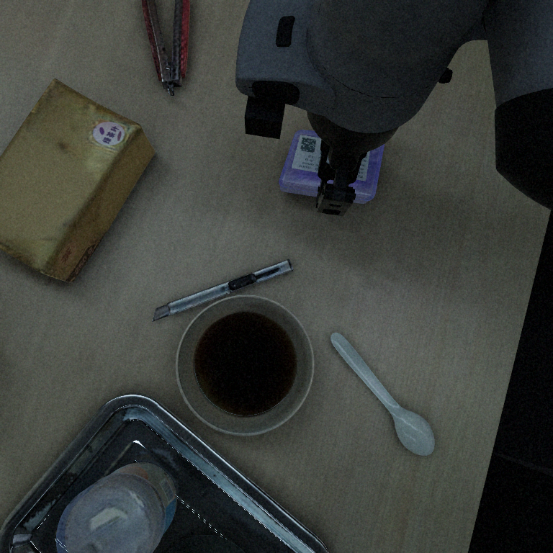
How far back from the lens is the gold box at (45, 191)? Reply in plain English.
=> 433 mm or so.
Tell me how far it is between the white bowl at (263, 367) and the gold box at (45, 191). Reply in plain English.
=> 250 mm
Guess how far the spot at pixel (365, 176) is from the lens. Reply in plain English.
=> Looks like 482 mm.
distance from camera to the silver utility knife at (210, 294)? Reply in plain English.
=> Estimated at 487 mm.
